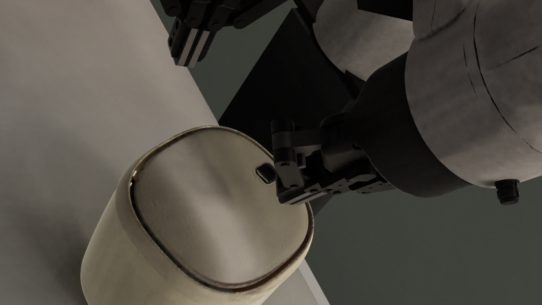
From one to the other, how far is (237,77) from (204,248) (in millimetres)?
1562

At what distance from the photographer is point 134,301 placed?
0.547 meters

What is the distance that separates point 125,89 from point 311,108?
272 mm

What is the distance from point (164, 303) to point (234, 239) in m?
0.061

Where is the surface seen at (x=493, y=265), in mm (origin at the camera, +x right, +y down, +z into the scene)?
(573, 290, 2080)

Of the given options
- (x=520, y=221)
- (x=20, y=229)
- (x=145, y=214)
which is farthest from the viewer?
(x=520, y=221)

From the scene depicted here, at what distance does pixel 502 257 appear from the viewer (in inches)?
83.29

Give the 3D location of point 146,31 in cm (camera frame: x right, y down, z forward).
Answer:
(-12.6, -12.3, 81.8)

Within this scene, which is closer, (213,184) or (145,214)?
(145,214)

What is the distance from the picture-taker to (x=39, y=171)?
0.661 m

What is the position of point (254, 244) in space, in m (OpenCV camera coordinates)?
(-0.011, 0.062, 0.544)

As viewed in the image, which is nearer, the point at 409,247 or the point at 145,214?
the point at 145,214

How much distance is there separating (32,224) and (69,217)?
3.1 cm

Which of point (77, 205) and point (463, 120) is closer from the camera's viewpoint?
point (463, 120)

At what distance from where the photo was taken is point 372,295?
6.011ft

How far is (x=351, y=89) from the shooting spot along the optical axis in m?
0.914

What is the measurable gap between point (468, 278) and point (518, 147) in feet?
5.726

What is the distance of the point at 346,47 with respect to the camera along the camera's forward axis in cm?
90.8

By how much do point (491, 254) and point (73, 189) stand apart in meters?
1.631

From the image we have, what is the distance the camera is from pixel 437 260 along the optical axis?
1.998 m

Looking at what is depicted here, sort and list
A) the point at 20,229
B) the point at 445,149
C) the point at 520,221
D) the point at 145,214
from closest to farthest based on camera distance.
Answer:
1. the point at 445,149
2. the point at 145,214
3. the point at 20,229
4. the point at 520,221

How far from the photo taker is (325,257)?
1836mm

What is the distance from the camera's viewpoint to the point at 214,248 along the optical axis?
0.528 m
